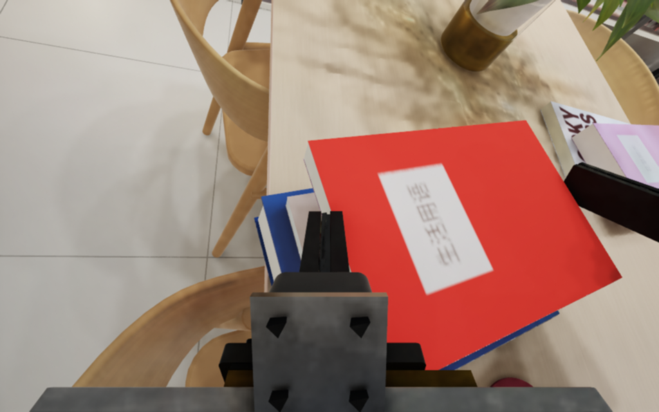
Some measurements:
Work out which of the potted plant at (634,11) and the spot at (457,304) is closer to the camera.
That would be the spot at (457,304).
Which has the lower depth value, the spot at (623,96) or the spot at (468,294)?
The spot at (468,294), it seems.
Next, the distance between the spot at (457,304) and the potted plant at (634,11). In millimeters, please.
Around 340 mm, point to point.
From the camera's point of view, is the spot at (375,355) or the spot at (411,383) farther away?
The spot at (411,383), by depth.
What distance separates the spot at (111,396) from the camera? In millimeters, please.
Approximately 74 mm.
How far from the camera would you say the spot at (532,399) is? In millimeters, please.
74 mm from the camera.
